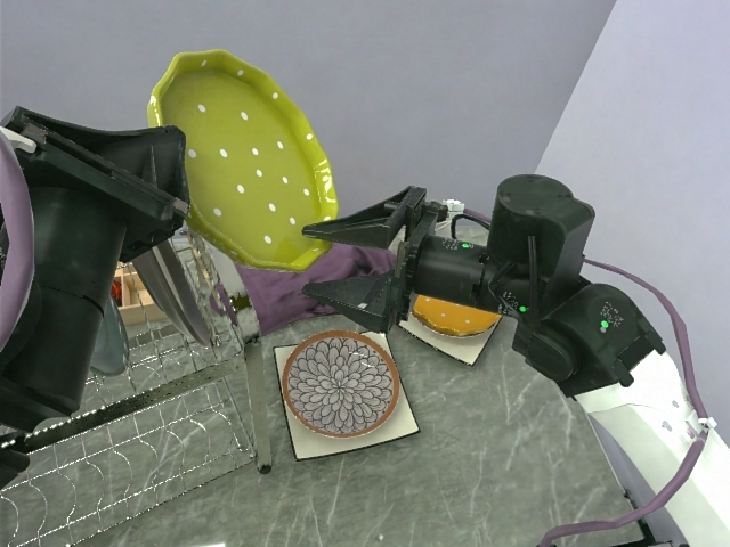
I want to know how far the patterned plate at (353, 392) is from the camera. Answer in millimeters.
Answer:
904 millimeters
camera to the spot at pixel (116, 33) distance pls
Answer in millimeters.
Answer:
766 millimeters
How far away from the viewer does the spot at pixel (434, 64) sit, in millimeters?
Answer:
887 millimeters
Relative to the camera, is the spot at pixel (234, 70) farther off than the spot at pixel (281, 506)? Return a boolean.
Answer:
False
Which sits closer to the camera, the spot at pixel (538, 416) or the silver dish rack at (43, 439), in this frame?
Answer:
The silver dish rack at (43, 439)
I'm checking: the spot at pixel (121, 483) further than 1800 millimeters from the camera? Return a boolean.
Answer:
False
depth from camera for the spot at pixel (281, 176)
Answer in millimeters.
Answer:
467 millimeters
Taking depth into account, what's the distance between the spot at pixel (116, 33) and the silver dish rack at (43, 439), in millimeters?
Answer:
595 millimeters
